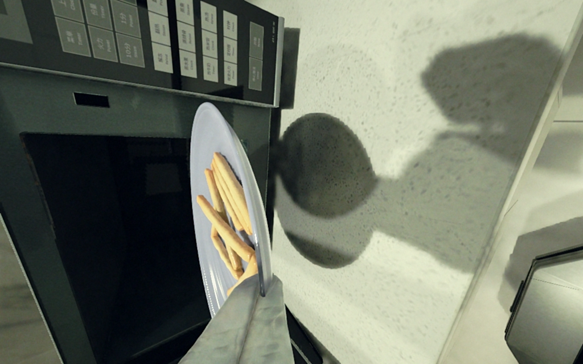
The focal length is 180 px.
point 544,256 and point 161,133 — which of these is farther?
point 544,256

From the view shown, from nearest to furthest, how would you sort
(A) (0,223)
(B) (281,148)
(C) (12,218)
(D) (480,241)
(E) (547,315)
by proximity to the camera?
(D) (480,241), (C) (12,218), (B) (281,148), (A) (0,223), (E) (547,315)

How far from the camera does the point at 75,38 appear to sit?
0.137m

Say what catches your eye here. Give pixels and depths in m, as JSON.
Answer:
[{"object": "french fry", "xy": [215, 198], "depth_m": 0.155}]

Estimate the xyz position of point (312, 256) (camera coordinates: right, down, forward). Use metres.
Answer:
(0.031, 0.108, 0.265)

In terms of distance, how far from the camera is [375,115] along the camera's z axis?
6.63 inches

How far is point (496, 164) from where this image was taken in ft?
0.362

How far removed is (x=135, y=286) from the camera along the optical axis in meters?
0.373

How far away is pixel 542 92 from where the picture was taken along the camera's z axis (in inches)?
3.72

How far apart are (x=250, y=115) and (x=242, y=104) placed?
1.8 cm

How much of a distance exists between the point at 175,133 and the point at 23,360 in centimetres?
76.3

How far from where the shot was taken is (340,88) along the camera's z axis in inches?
7.78

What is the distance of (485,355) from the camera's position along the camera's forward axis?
73.3 cm

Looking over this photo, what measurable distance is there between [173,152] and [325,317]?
1.618 feet

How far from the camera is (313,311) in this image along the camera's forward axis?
0.277 m

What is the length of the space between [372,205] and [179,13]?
0.250 meters

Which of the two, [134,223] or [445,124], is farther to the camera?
[134,223]

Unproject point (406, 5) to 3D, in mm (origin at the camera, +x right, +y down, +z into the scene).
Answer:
(88, -134, 140)
